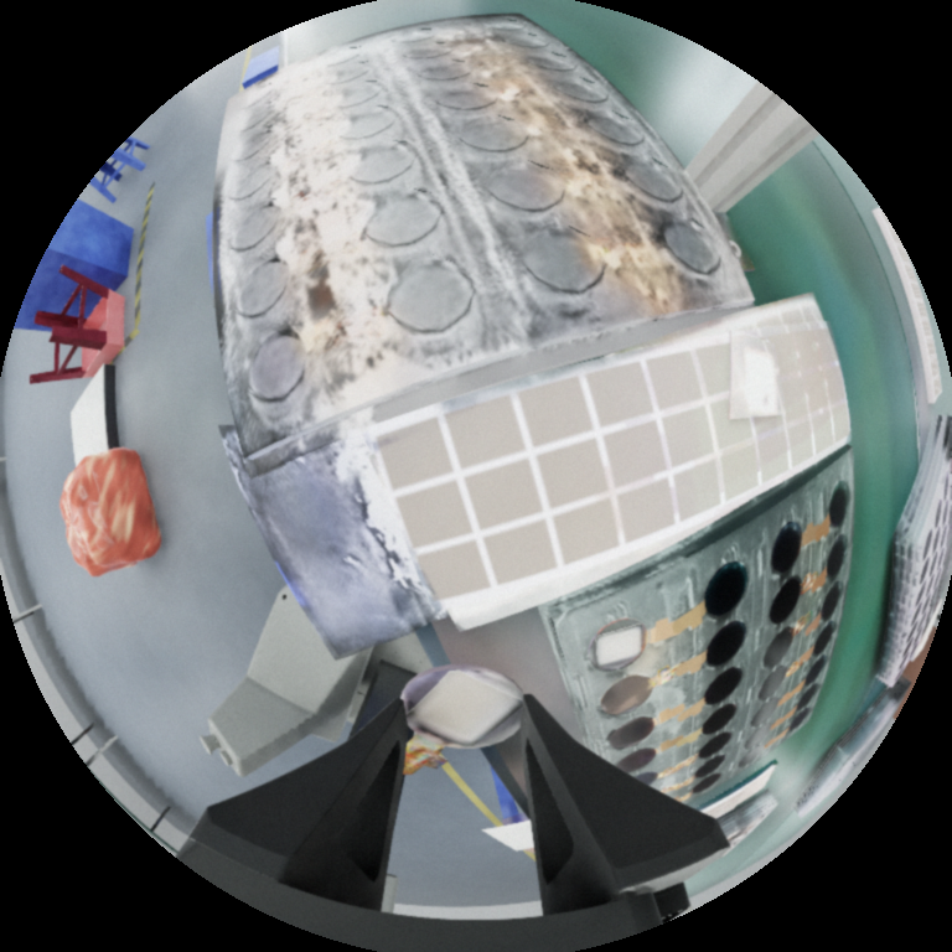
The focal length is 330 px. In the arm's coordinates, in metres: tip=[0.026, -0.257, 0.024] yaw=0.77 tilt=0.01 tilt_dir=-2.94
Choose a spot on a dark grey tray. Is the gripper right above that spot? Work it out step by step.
Dark grey tray: at (666, 591)
Spot straight below the gripper: (468, 615)
Gap right in the picture ≈ 0.122 m
Gap up in the picture ≈ -0.005 m, ignoring height (the point only appears above the landing spot because of the viewpoint)
Picture right, in the arm's axes = (cos(yaw), sin(yaw)) = (cos(0.77), sin(0.77)) = (0.718, 0.696)
Picture up, in the arm's axes = (-sin(yaw), cos(yaw)) = (-0.696, 0.718)
Move = gap right × picture right + gap up × picture up = 0.122 × (0.718, 0.696) + (-0.005) × (-0.696, 0.718) = (0.091, 0.081) m
Target = tip + move = (0.026, -0.257) + (0.091, 0.081) = (0.117, -0.176) m
Distance to move = √(0.091² + 0.081²) = 0.122 m
Lined up (within 0.02 m)? 0.122 ≥ 0.02, so no
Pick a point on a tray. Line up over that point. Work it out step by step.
Tray: at (480, 216)
Spot straight below the gripper: (468, 615)
Gap right in the picture ≈ 0.005 m
Gap up in the picture ≈ 0.202 m
Picture right, in the arm's axes = (cos(yaw), sin(yaw)) = (cos(0.77), sin(0.77)) = (0.718, 0.696)
Picture up, in the arm's axes = (-sin(yaw), cos(yaw)) = (-0.696, 0.718)
Move = gap right × picture right + gap up × picture up = 0.005 × (0.718, 0.696) + 0.202 × (-0.696, 0.718) = (-0.137, 0.149) m
Target = tip + move = (0.026, -0.257) + (-0.137, 0.149) = (-0.111, -0.108) m
Distance to move = √((-0.137)² + 0.149²) = 0.202 m
Lined up already (within 0.02 m)? 0.202 ≥ 0.02, so no
